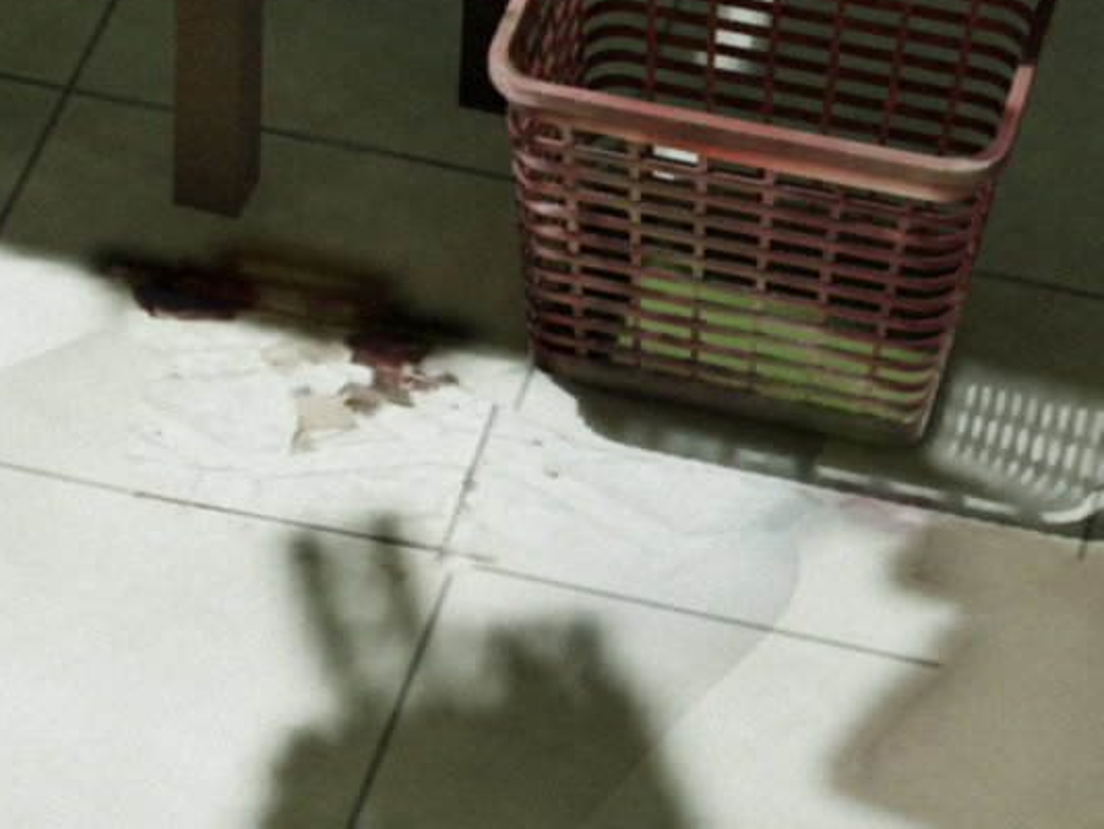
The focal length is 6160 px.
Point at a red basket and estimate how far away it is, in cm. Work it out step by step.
Pixel: (757, 300)
Edge pixels: (500, 92), (994, 193)
Span in the image = sqrt((994 - 500)^2 + (193 - 92)^2) = 504 px
Actual span ≈ 33.1 cm
Distance = focal length * actual span / span in the image = 6160 * 33.1 / 504 = 404.6 cm
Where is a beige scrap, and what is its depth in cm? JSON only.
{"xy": [317, 424], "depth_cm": 421.6}
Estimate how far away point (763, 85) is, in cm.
432.3
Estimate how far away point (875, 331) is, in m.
4.302
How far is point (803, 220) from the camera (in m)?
4.084
